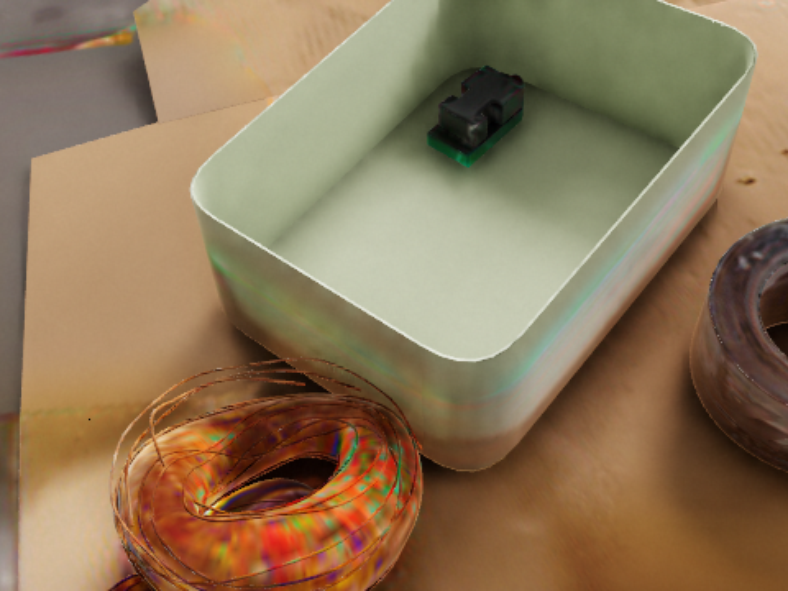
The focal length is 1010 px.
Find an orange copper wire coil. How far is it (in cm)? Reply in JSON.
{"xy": [181, 458], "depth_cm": 31.6}
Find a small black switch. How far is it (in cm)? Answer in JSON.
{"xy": [462, 123], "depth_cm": 42.0}
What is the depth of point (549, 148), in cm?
42.8
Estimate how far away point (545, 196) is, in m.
0.413
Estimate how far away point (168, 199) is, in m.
0.445
